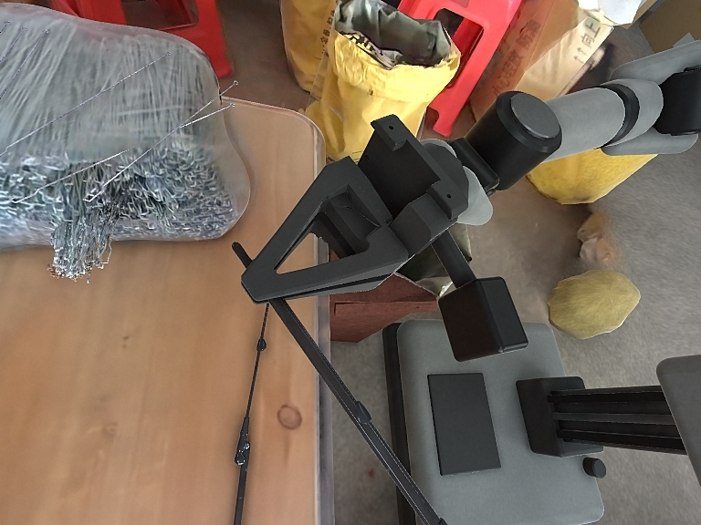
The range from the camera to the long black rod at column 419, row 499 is 0.146 meters.
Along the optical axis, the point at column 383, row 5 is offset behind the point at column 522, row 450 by 0.125 meters.
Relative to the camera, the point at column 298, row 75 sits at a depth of 1.223 meters.
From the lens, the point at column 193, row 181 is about 0.246 meters away.
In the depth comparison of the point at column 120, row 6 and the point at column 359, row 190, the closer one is the point at column 359, row 190.
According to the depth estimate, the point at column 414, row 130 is 0.912 meters from the camera.
